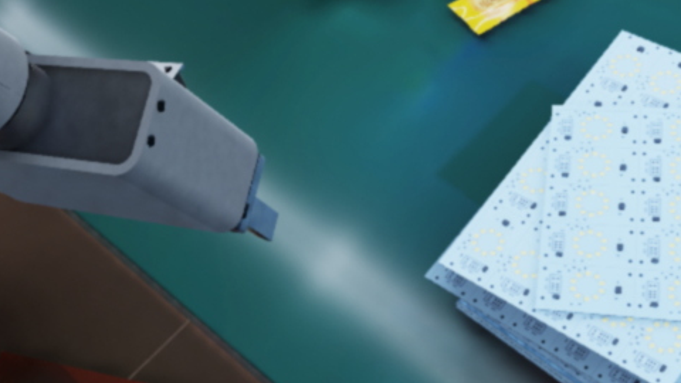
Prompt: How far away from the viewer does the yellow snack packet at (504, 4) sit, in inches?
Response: 36.8

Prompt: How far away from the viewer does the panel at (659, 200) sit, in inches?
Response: 27.2

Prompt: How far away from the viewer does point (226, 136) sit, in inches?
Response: 16.8

